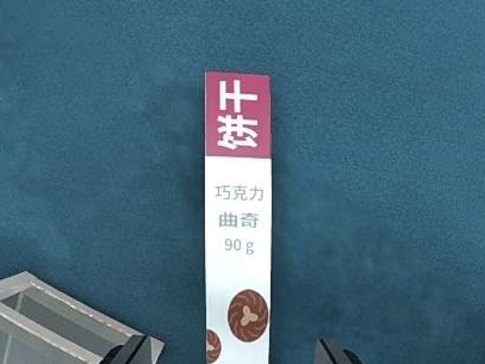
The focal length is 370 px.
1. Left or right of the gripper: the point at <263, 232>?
right
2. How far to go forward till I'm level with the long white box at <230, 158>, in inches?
3.4 in
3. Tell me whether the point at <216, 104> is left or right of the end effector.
left
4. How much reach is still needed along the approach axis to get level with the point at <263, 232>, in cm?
9.0 cm
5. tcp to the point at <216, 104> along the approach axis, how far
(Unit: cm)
8.7 cm
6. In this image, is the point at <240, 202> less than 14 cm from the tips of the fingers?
yes
